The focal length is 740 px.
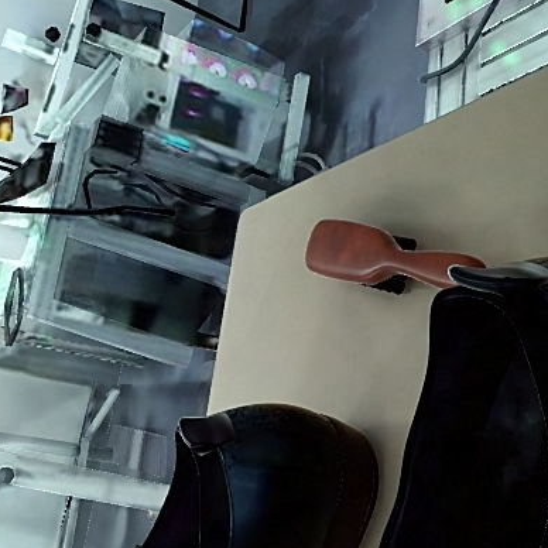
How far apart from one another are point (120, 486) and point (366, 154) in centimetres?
139.5

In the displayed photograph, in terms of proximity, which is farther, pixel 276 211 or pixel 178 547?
pixel 276 211

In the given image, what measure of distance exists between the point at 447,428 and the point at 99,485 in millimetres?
1530

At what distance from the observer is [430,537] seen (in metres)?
0.261

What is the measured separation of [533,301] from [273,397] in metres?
0.311

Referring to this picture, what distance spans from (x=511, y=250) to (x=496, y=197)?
0.105ft

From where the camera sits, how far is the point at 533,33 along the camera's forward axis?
560mm

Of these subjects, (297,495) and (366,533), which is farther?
(366,533)

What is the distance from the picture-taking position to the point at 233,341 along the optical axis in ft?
1.891

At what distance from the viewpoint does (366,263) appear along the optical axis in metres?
0.396

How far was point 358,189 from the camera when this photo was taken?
476 millimetres

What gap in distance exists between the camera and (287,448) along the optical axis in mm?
361

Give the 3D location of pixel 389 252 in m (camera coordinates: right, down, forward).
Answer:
(0.059, -0.011, 0.381)

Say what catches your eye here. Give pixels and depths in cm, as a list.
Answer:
- shoe brush (387, 256): 38.1 cm

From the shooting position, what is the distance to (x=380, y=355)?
0.416 meters

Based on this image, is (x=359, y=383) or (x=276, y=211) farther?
(x=276, y=211)

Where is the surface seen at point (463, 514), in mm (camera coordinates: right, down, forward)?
(69, 87, 278)

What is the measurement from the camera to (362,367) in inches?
16.83
